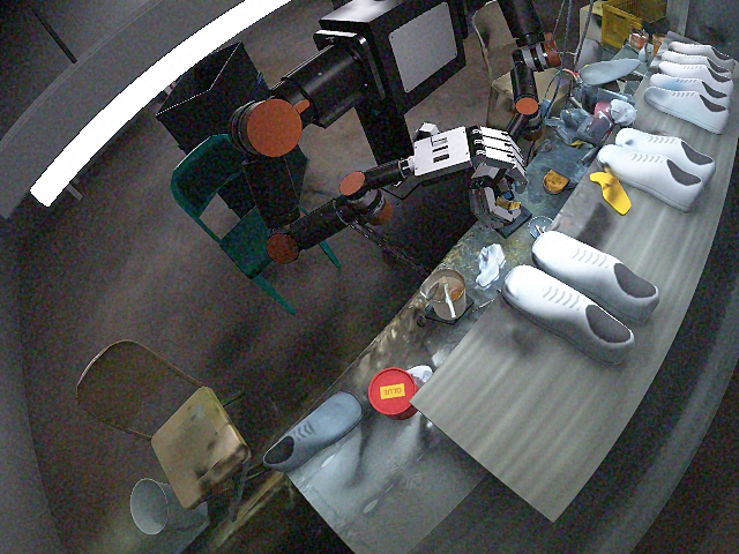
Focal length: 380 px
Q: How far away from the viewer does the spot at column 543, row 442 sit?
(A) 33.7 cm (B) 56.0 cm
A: B
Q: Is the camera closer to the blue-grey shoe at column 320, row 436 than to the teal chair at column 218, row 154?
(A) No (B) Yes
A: B
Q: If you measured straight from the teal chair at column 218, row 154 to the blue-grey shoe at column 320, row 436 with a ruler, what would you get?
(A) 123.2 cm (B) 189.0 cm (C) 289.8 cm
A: A
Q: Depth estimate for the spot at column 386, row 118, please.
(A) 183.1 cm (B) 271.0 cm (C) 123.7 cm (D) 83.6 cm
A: C
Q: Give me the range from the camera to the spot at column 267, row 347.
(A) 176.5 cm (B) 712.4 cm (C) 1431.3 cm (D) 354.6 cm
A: A
